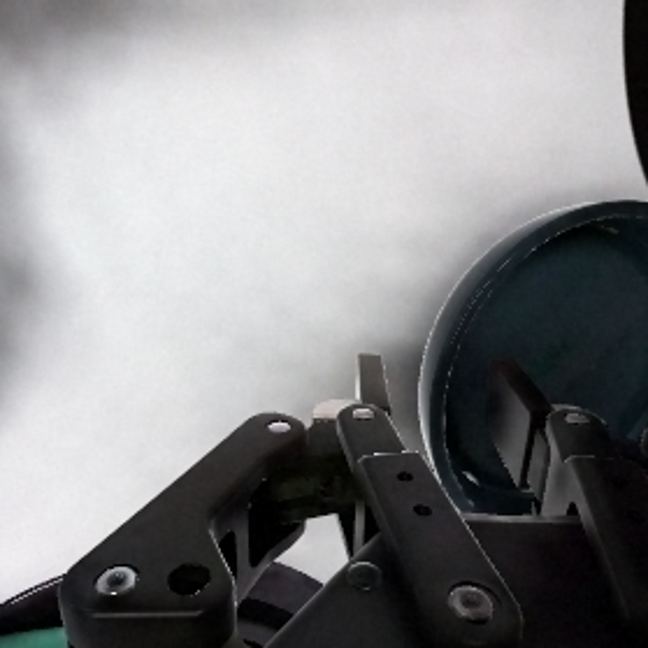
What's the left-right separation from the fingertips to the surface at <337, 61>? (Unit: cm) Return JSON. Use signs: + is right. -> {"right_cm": -2.9}
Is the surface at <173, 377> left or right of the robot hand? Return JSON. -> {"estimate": "left"}
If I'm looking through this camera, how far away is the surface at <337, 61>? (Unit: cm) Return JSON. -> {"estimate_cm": 15.8}
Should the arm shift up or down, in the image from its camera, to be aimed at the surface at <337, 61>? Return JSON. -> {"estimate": "up"}
